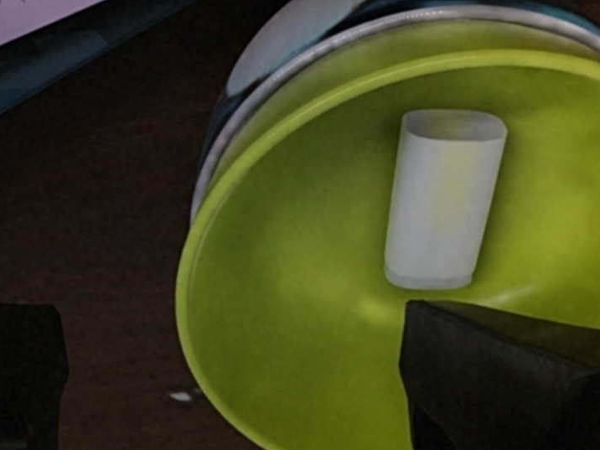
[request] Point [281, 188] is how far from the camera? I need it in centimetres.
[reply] It's 20.7 cm away.
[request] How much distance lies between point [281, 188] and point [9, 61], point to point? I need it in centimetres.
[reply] Straight line: 6.8 cm.
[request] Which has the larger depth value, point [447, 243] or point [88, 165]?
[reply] Point [88, 165], by depth.
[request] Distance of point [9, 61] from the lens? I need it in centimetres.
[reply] 19.4 cm, roughly.
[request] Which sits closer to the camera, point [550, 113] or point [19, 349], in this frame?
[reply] Point [19, 349] sits closer.
